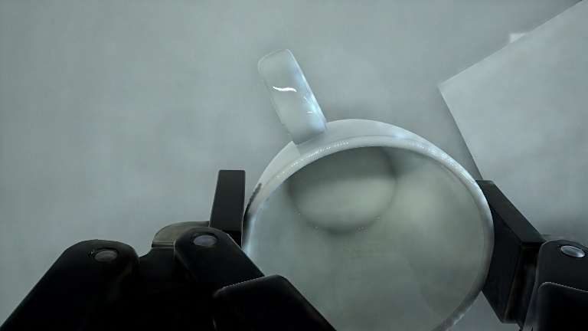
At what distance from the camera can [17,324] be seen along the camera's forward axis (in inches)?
3.59

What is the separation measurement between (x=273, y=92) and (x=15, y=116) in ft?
0.33

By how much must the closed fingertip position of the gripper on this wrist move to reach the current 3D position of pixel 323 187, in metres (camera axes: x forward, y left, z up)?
(0.013, 0.007, 0.003)

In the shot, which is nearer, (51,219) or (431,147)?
(431,147)

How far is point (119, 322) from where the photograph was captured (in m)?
0.11

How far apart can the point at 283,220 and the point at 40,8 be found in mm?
97

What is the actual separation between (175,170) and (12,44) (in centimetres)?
6.3

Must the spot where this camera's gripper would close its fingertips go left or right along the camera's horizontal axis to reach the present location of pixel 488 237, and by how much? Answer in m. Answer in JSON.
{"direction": "right", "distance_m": 0.031}

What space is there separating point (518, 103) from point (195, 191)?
111mm

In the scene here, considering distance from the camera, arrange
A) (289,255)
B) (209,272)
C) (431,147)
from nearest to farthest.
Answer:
(209,272) < (431,147) < (289,255)

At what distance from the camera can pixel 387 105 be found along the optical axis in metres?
0.20

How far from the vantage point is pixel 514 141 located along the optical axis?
20.1 cm

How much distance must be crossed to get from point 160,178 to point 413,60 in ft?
0.30

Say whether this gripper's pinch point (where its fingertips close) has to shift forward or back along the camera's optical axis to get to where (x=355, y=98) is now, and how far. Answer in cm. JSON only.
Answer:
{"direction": "forward", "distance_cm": 2.4}

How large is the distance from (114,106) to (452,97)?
0.11m

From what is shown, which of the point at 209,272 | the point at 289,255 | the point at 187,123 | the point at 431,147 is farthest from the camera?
the point at 187,123

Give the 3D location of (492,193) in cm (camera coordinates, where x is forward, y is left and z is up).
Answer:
(15.7, -5.2, -0.7)

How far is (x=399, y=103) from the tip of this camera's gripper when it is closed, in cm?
4.4

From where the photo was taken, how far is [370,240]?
188 millimetres

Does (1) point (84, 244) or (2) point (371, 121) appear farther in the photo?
(2) point (371, 121)

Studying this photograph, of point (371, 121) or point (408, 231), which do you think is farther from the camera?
point (408, 231)

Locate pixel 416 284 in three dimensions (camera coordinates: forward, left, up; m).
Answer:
(0.169, -0.035, -0.034)

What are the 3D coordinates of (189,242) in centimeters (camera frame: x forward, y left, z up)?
(11.7, 2.0, -1.5)

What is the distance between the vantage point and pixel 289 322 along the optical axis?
0.293 feet

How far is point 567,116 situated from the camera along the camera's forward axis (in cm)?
20.0

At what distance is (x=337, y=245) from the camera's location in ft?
0.62

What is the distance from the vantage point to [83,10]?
0.600 ft
